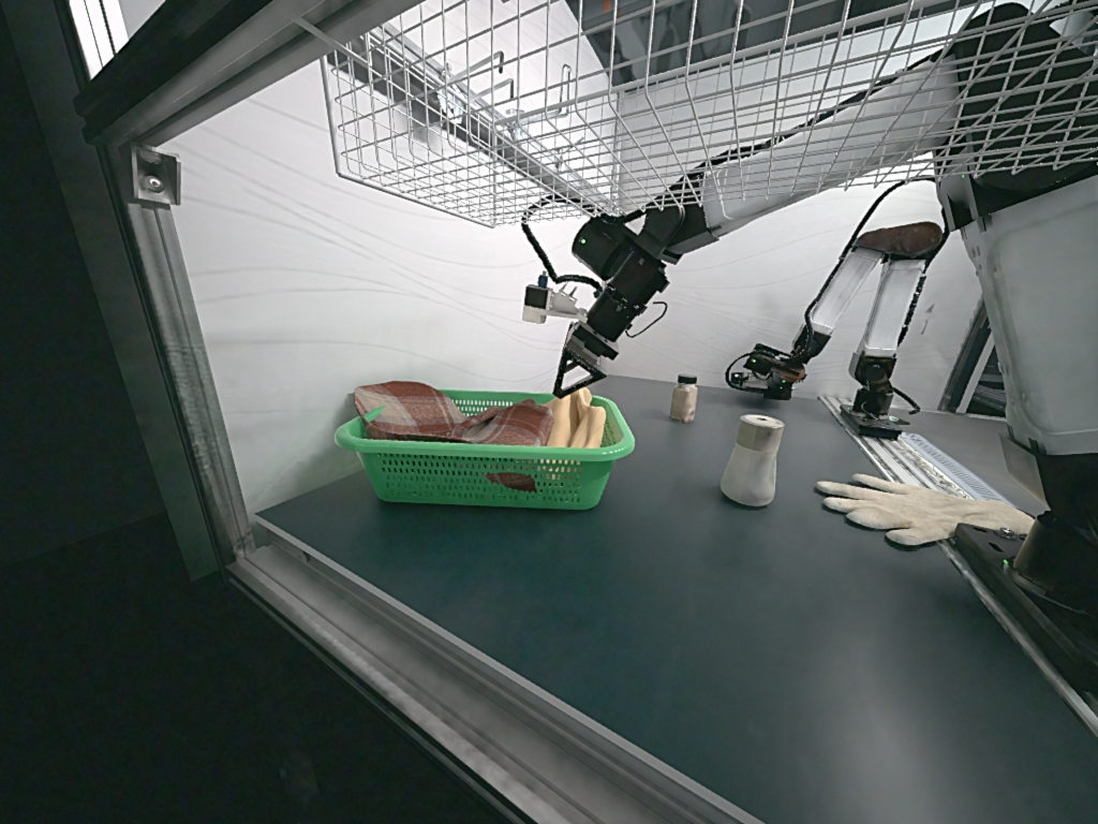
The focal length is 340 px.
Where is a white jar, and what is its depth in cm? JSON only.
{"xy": [743, 484], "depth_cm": 45.7}
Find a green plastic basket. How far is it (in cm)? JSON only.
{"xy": [598, 464], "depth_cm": 40.8}
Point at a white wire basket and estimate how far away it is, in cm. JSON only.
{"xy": [323, 60], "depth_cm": 18.0}
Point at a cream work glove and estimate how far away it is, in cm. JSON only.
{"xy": [911, 513], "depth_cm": 43.5}
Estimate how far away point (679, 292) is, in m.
1.21
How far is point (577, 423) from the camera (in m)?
0.59
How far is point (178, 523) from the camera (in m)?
0.39
